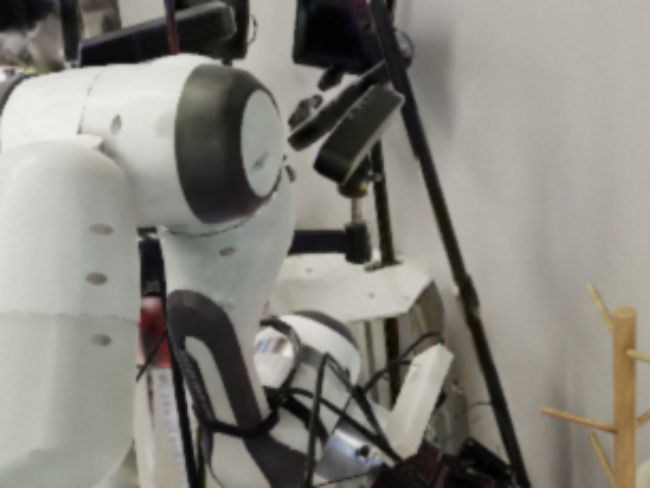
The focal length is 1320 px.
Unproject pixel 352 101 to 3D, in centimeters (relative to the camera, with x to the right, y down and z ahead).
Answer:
(4.5, -23.1, 214.2)

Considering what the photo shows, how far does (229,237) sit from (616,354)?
0.476 metres

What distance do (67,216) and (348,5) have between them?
55.62 inches

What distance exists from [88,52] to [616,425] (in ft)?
2.538

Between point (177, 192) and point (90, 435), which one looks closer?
point (90, 435)

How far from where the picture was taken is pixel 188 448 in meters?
1.906

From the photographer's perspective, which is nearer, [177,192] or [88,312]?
[88,312]

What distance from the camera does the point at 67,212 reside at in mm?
757

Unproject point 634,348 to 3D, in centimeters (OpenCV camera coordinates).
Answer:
(30.0, 10.1, 128.6)

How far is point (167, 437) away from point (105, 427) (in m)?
1.239

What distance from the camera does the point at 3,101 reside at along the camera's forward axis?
2.846ft

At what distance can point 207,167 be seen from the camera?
32.18 inches

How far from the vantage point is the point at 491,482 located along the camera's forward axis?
50.83 inches

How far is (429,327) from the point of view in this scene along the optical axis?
7.405 feet

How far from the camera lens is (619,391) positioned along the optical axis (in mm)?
1305

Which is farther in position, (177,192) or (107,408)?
(177,192)

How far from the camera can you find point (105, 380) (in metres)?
0.758

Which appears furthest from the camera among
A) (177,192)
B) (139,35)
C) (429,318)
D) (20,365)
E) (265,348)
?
(429,318)

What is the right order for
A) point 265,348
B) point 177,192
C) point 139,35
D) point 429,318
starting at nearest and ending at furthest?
point 177,192 < point 265,348 < point 139,35 < point 429,318

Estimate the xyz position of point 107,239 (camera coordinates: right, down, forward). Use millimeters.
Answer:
(-126, -3, 768)

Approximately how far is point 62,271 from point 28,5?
2146mm

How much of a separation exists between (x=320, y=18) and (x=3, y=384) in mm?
1468

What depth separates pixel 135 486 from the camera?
3.064 meters
